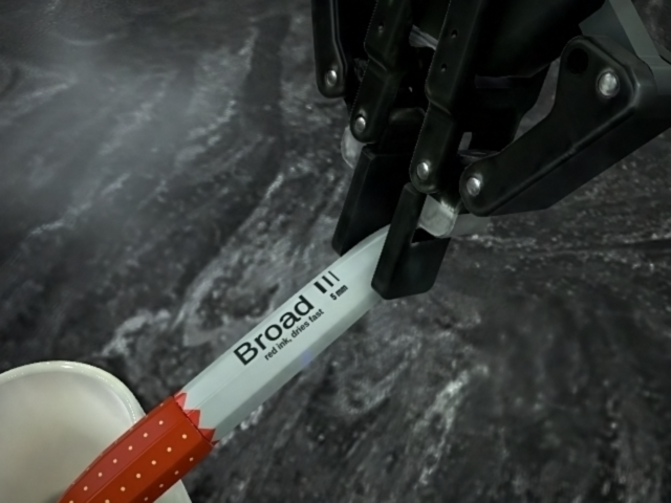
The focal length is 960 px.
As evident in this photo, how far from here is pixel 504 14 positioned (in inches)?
9.29

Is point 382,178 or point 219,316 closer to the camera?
point 382,178

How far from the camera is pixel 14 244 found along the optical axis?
23.31 inches

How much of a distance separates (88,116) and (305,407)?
0.977 feet

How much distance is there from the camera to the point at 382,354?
0.51m

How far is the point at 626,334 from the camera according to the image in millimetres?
509

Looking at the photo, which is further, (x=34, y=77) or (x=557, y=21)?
(x=34, y=77)

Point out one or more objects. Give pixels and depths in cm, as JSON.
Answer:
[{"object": "marker", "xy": [224, 386], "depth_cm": 28.0}]

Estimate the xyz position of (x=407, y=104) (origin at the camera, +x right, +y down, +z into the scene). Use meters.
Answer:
(0.021, -0.044, 0.285)

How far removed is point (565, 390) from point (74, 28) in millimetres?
485

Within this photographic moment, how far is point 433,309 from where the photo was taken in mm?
531

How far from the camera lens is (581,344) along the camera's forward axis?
0.51 meters

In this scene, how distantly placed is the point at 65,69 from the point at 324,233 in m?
0.27

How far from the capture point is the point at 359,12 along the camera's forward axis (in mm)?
289

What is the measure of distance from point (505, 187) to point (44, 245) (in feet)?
1.36

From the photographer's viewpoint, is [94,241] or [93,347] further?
[94,241]

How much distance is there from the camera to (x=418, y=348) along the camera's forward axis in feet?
1.68

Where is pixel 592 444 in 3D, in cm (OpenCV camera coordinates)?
(12.5, 9.4, 46.6)
